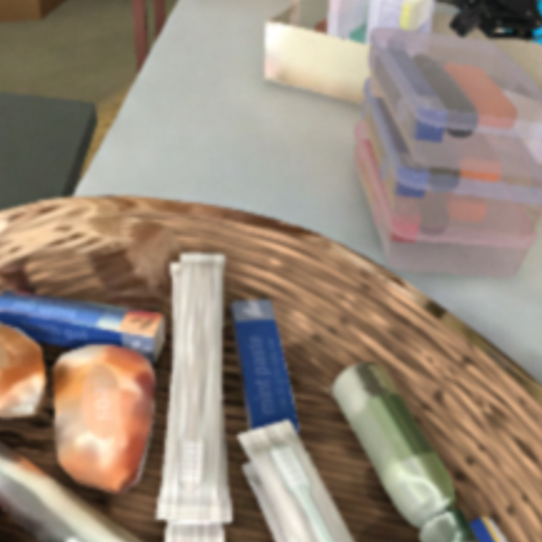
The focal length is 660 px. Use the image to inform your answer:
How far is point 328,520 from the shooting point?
0.24 metres

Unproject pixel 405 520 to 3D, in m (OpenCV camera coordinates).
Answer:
(0.064, 0.109, 0.280)

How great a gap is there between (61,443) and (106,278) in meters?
0.13

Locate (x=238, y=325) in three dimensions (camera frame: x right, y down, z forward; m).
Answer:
(-0.017, 0.029, 0.347)

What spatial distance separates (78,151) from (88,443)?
0.49 metres

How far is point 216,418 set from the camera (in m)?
0.28

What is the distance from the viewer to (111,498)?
272mm

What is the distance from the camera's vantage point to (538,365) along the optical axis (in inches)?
15.43

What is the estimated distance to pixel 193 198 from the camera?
19.83 inches

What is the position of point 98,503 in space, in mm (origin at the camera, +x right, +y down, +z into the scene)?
(-75, 102, 269)

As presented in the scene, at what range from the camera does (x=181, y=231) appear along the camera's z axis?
394 mm

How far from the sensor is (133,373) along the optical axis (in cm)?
30.9

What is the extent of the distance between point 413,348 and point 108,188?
0.943 feet

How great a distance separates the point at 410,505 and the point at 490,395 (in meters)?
0.07

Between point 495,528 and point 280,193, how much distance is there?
315 mm

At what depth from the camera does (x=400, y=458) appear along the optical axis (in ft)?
0.92

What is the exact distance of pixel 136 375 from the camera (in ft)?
1.01
